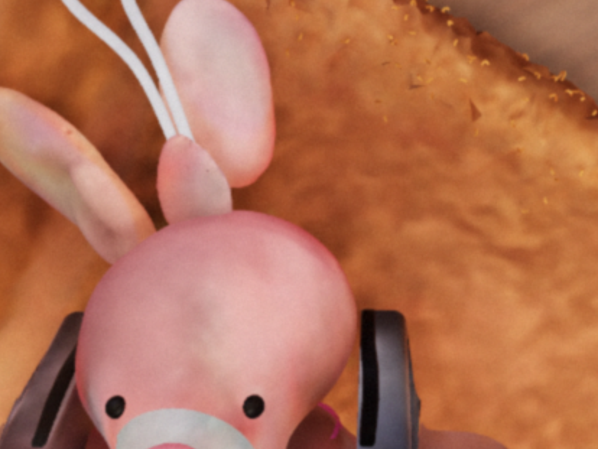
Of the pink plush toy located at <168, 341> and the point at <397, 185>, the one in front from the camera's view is the pink plush toy located at <168, 341>.
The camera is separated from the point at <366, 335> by 13.4 cm.
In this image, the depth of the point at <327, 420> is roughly 13.7 cm.
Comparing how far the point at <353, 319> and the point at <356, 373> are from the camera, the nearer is the point at <353, 319>.
